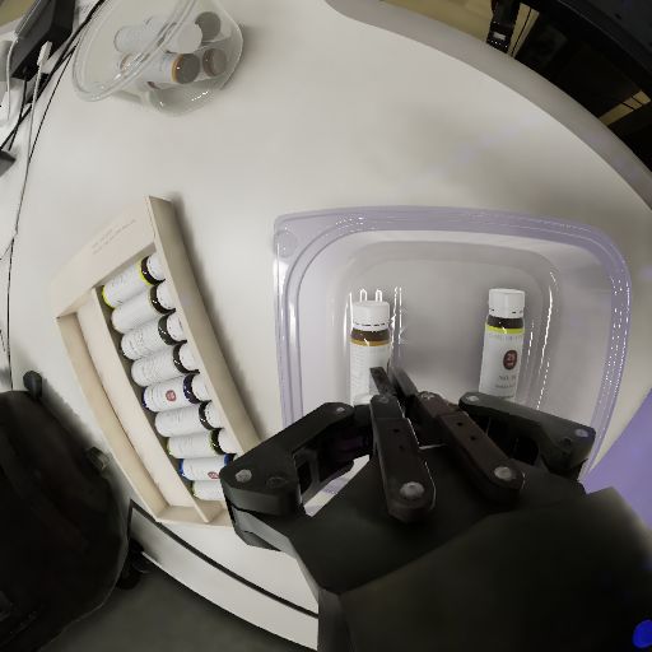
The actual distance between the light wooden box at (87, 348) and pixel (580, 218) is close to 440mm.
Going straight from the clear plastic container at (218, 42) to pixel (170, 636) covers 715mm.
In this photo, of the clear plastic container at (218, 42) and the light wooden box at (87, 348), the one closer to the camera is the clear plastic container.
